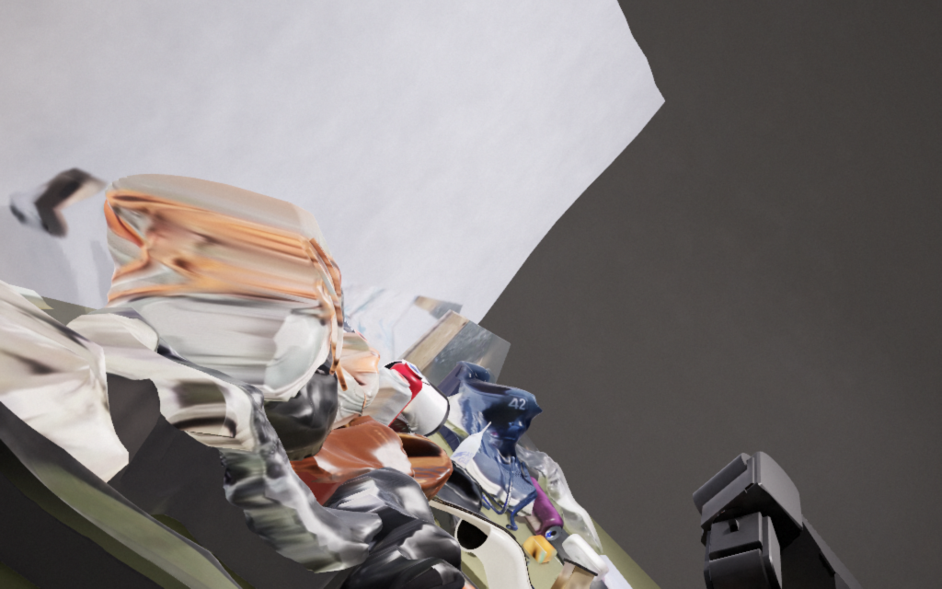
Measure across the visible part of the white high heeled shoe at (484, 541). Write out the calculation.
True size ≈ 4.9 cm
Edge pixels: (470, 552), (503, 528)
Size in pixels = √((503 - 470)² + (552 - 528)²) = 41 px
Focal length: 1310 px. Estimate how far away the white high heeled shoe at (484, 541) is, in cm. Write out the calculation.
Distance from the camera = focal length · true size / size in pixels = 1310 · 4.9 / 41 = 156.6 cm
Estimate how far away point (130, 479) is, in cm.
102.3
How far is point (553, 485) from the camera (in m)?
2.315
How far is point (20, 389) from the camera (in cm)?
87.5
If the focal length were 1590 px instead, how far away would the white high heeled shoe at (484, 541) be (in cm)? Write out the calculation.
Distance from the camera = focal length · true size / size in pixels = 1590 · 4.9 / 41 = 190.0 cm
